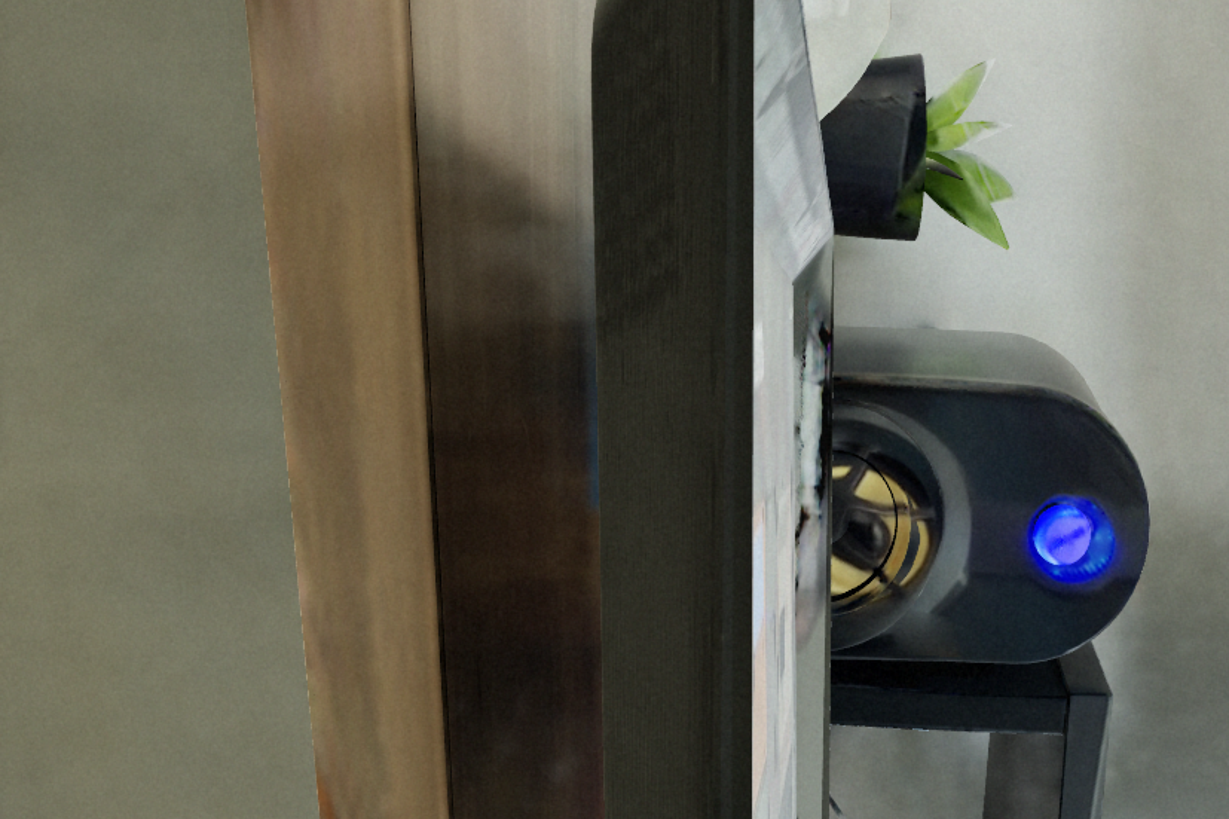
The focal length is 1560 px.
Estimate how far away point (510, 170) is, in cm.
22.7
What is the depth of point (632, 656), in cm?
11.1
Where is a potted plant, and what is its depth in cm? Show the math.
Pixel: (890, 159)
Endpoints: (914, 240), (924, 73)
Span in the image = sqrt((924 - 914)^2 + (240 - 73)^2) = 167 px
Real span: about 7.2 cm
Distance from the camera = focal length * real span / span in the image = 1560 * 7.2 / 167 = 67.3 cm
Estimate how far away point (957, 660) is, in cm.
62.6
